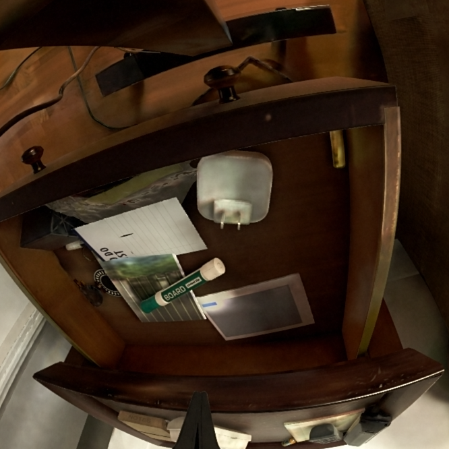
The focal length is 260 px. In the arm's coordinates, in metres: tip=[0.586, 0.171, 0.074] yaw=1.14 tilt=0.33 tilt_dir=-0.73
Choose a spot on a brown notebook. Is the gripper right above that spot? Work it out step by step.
Brown notebook: at (150, 423)
Where the gripper would land: (227, 213)
Error right in the picture ≈ -0.102 m
Error up in the picture ≈ -0.324 m
Picture right, in the arm's axes = (cos(yaw), sin(yaw)) = (cos(1.14), sin(1.14)) = (0.418, 0.909)
Picture up, in the arm's axes = (-sin(yaw), cos(yaw)) = (-0.909, 0.418)
Move = error right × picture right + error up × picture up = -0.102 × (0.418, 0.909) + (-0.324) × (-0.909, 0.418) = (0.252, -0.228) m
Goal = tip + move = (0.586, 0.171) + (0.252, -0.228) = (0.838, -0.057) m
Length of the move = √(0.252² + (-0.228)²) = 0.340 m
Lined up (within 0.02 m)? 0.340 ≥ 0.02, so no
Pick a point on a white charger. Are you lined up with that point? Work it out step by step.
White charger: at (232, 186)
Where the gripper would land: (227, 213)
Error right in the picture ≈ 0.006 m
Error up in the picture ≈ 0.036 m
Picture right, in the arm's axes = (cos(yaw), sin(yaw)) = (cos(1.14), sin(1.14)) = (0.418, 0.909)
Picture up, in the arm's axes = (-sin(yaw), cos(yaw)) = (-0.909, 0.418)
Move = error right × picture right + error up × picture up = 0.006 × (0.418, 0.909) + 0.036 × (-0.909, 0.418) = (-0.030, 0.021) m
Goal = tip + move = (0.586, 0.171) + (-0.030, 0.021) = (0.556, 0.192) m
Length of the move = √((-0.030)² + 0.021²) = 0.037 m
Lined up (within 0.02 m)? 0.037 ≥ 0.02, so no
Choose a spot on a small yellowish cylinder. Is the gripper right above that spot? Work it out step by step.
Small yellowish cylinder: at (338, 141)
Where the gripper would land: (227, 213)
Error right in the picture ≈ 0.084 m
Error up in the picture ≈ 0.076 m
Picture right, in the arm's axes = (cos(yaw), sin(yaw)) = (cos(1.14), sin(1.14)) = (0.418, 0.909)
Picture up, in the arm's axes = (-sin(yaw), cos(yaw)) = (-0.909, 0.418)
Move = error right × picture right + error up × picture up = 0.084 × (0.418, 0.909) + 0.076 × (-0.909, 0.418) = (-0.034, 0.108) m
Goal = tip + move = (0.586, 0.171) + (-0.034, 0.108) = (0.552, 0.279) m
Length of the move = √((-0.034)² + 0.108²) = 0.113 m
Lined up (within 0.02 m)? 0.113 ≥ 0.02, so no
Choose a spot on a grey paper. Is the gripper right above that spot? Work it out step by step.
Grey paper: at (232, 308)
Where the gripper would land: (227, 213)
Error right in the picture ≈ 0.011 m
Error up in the picture ≈ -0.132 m
Picture right, in the arm's axes = (cos(yaw), sin(yaw)) = (cos(1.14), sin(1.14)) = (0.418, 0.909)
Picture up, in the arm's axes = (-sin(yaw), cos(yaw)) = (-0.909, 0.418)
Move = error right × picture right + error up × picture up = 0.011 × (0.418, 0.909) + (-0.132) × (-0.909, 0.418) = (0.125, -0.045) m
Goal = tip + move = (0.586, 0.171) + (0.125, -0.045) = (0.711, 0.126) m
Length of the move = √(0.125² + (-0.045)²) = 0.133 m
Lined up (within 0.02 m)? 0.133 ≥ 0.02, so no
